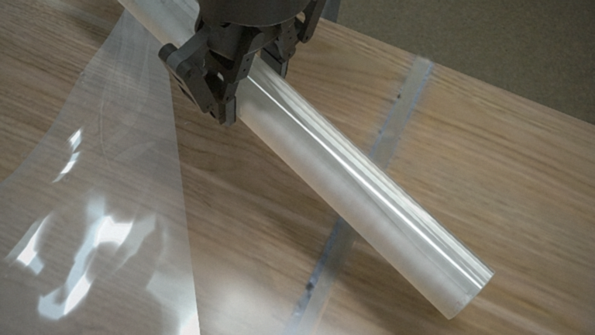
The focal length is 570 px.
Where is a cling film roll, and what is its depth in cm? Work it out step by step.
Location: (345, 187)
Edge pixels: (334, 209), (376, 163)
Span in the image = √((376 - 334)² + (209 - 163)²) = 62 px
True span ≈ 4.4 cm
Distance from the camera = focal length · true span / span in the image = 570 · 4.4 / 62 = 40.5 cm
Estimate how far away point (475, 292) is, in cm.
36.2
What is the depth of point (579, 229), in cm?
49.7
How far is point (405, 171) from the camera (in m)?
0.51
